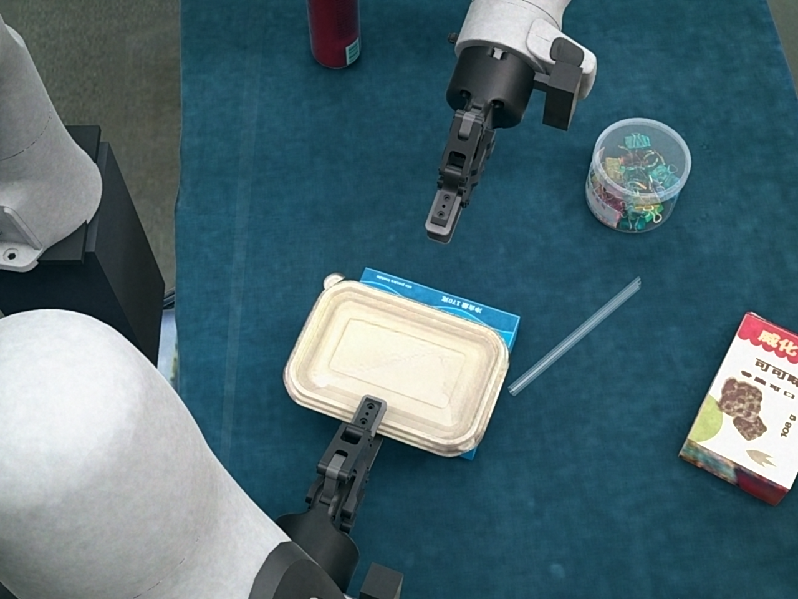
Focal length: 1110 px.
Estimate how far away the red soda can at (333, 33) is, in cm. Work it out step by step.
True size: about 5.6 cm
Edge pixels: (309, 34), (360, 32)
Size in pixels = sqrt((360 - 309)^2 + (34 - 32)^2) = 51 px
Depth = focal length * true size / size in pixels = 1110 * 5.6 / 51 = 121.9 cm
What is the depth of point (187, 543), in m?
0.49
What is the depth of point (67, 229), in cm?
115.5
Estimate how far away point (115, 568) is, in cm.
46.1
